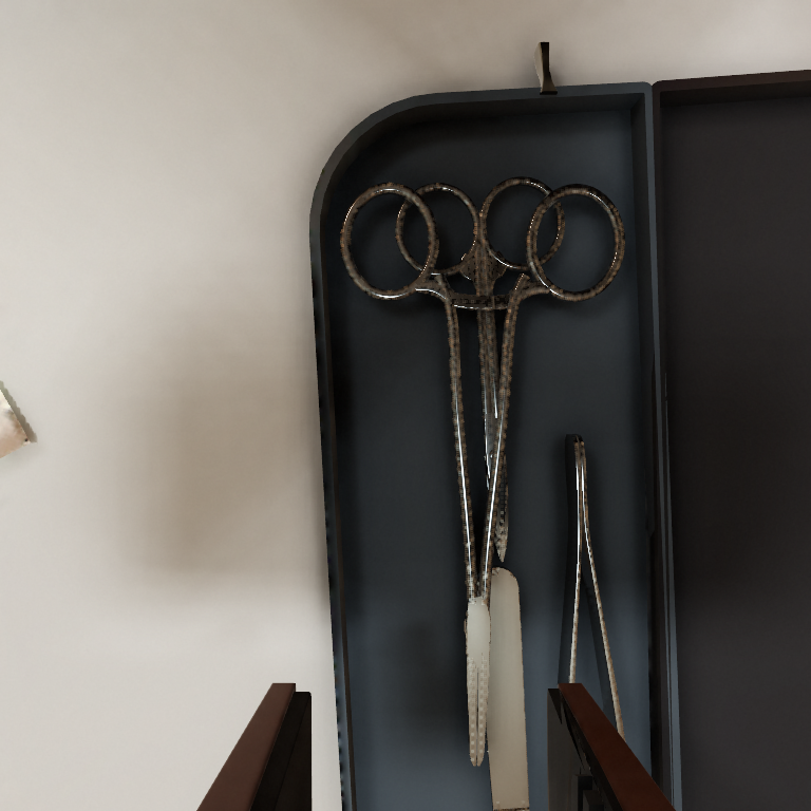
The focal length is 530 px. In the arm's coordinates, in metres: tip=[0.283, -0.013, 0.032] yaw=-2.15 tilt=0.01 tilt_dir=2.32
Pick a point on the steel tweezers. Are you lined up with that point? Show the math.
Steel tweezers: at (577, 500)
Spot straight below the gripper: (419, 611)
Offset right in the image ≈ 0.042 m
Offset up in the image ≈ 0.036 m
Image right, in the arm's axes = (cos(yaw), sin(yaw)) = (cos(-2.15), sin(-2.15)) = (-0.547, -0.837)
Image up, in the arm's axes = (-sin(yaw), cos(yaw)) = (0.837, -0.547)
Move = offset right × image right + offset up × image up = 0.042 × (-0.547, -0.837) + 0.036 × (0.837, -0.547) = (0.007, -0.055) m
New position = tip + move = (0.283, -0.013) + (0.007, -0.055) = (0.290, -0.068) m
Length of the move = √(0.007² + (-0.055)²) = 0.055 m
Lined up (within 0.02 m)? 0.055 ≥ 0.02, so no
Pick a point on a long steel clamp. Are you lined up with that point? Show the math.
Long steel clamp: at (473, 614)
Spot straight below the gripper: (419, 611)
Offset right in the image ≈ 0.015 m
Offset up in the image ≈ 0.003 m
Image right, in the arm's axes = (cos(yaw), sin(yaw)) = (cos(-2.15), sin(-2.15)) = (-0.547, -0.837)
Image up, in the arm's axes = (-sin(yaw), cos(yaw)) = (0.837, -0.547)
Move = offset right × image right + offset up × image up = 0.015 × (-0.547, -0.837) + 0.003 × (0.837, -0.547) = (-0.006, -0.014) m
New position = tip + move = (0.283, -0.013) + (-0.006, -0.014) = (0.277, -0.027) m
Length of the move = √((-0.006)² + (-0.014)²) = 0.015 m
Lined up (within 0.02 m)? 0.015 < 0.02, so yes
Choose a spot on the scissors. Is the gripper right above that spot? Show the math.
Scissors: at (487, 259)
Spot straight below the gripper: (419, 611)
Offset right in the image ≈ 0.018 m
Offset up in the image ≈ 0.102 m
Image right, in the arm's axes = (cos(yaw), sin(yaw)) = (cos(-2.15), sin(-2.15)) = (-0.547, -0.837)
Image up, in the arm's axes = (-sin(yaw), cos(yaw)) = (0.837, -0.547)
Move = offset right × image right + offset up × image up = 0.018 × (-0.547, -0.837) + 0.102 × (0.837, -0.547) = (0.076, -0.071) m
New position = tip + move = (0.283, -0.013) + (0.076, -0.071) = (0.359, -0.084) m
Length of the move = √(0.076² + (-0.071)²) = 0.104 m
Lined up (within 0.02 m)? 0.104 ≥ 0.02, so no
